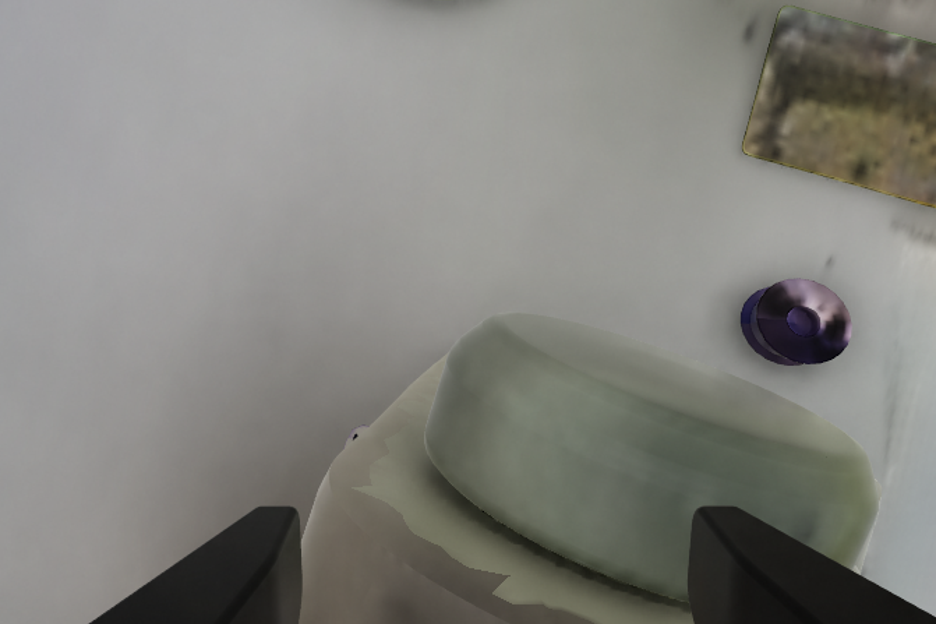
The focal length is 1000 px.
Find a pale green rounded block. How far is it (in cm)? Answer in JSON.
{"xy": [543, 426], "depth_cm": 15.2}
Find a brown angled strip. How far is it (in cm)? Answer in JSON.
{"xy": [896, 133], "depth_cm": 31.9}
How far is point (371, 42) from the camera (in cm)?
35.6
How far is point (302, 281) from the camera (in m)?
0.364
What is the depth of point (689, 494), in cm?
14.5
